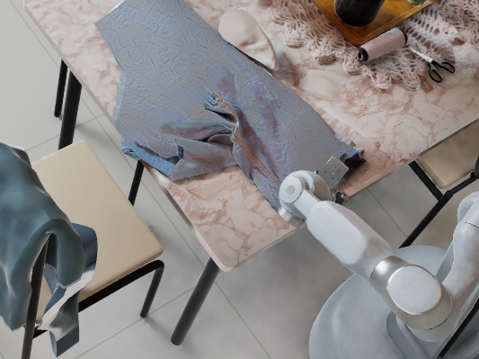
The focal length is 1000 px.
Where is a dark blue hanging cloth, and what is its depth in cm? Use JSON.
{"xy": [12, 192], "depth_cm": 182.8}
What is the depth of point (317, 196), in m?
1.91
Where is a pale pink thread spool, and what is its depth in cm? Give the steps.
Pixel: (376, 44)
Edges: (358, 57), (406, 33)
Size in pixels = √((406 − 358)² + (57 − 33)²) = 54 px
True size ≈ 13.9 cm
Depth = focal length × true size ÷ size in pixels = 1000 × 13.9 ÷ 54 = 257.4 cm
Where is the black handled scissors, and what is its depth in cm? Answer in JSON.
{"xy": [424, 55], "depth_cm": 252.7}
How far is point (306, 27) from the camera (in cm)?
247.3
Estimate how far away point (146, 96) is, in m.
2.26
